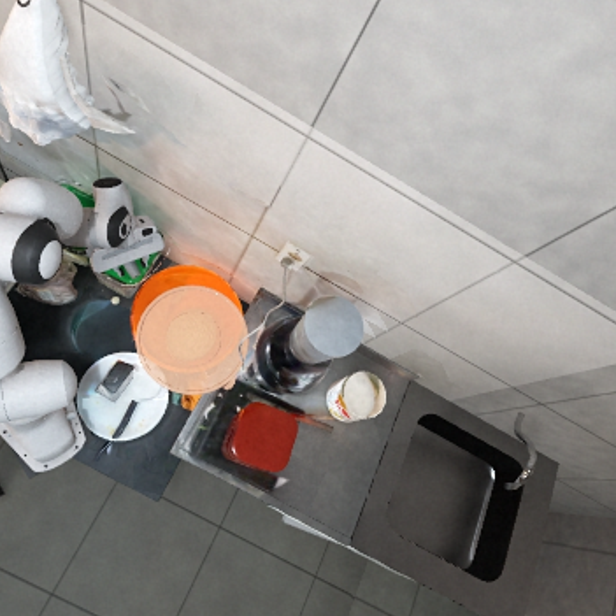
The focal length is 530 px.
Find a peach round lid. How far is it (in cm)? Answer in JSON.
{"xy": [192, 320], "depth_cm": 155.1}
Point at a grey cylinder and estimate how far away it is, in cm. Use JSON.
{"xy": [318, 334], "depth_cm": 128.7}
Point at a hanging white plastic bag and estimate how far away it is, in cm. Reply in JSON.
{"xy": [32, 100], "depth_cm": 102.6}
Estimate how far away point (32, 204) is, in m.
0.917
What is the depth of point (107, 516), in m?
2.107
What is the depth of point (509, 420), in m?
1.676
